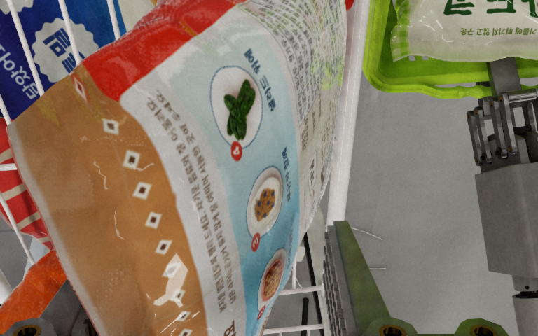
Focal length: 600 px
The gripper needs to line up with the spot at pixel <532, 161>; what side-to-side move does that take? In cm, please. Count right as positive. Answer: +23.8
Aligning with the spot at pixel <7, 41>. Lateral correction? Vertical correction? In cm, please. Use signs: + is right and up. Answer: [-13.9, +3.4]
Lateral shift needed to align the end effector with the spot at pixel <532, 194>? In cm, please. Positive means right. Answer: +22.9
How far forward, along the gripper's axis, is the spot at pixel <532, 194> from the tips of the jaws? In cm, please. Answer: 27.0
Ignoring left-right and up-down, how far ahead of the fingers along the gripper's pointing direction is the spot at pixel <532, 161>? In cm, please. Answer: 30.1
